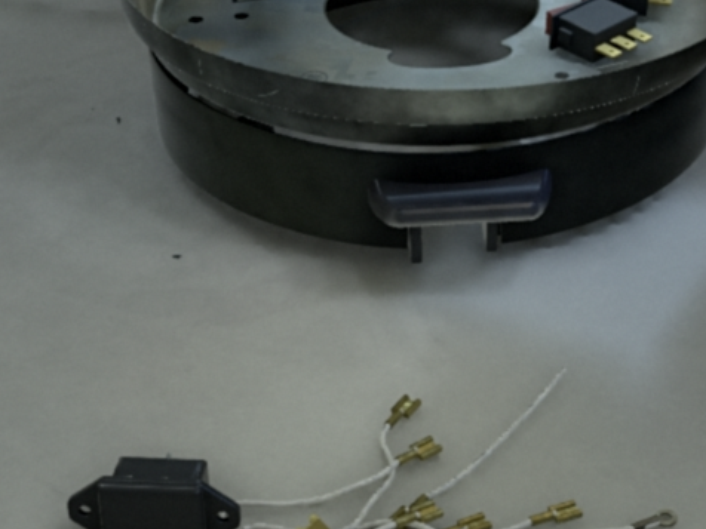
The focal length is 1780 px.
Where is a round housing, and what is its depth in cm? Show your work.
Position in the image: (246, 183)
Edges: (169, 154), (698, 156)
Apparent span = √((698 − 169)² + (156 − 154)²) = 529 px
Physical span ≈ 19.0 cm
Depth = focal length × physical span ÷ apparent span = 1780 × 19.0 ÷ 529 = 63.9 cm
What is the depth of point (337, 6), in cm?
76.1
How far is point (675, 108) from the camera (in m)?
0.615
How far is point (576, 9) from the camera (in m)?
0.628
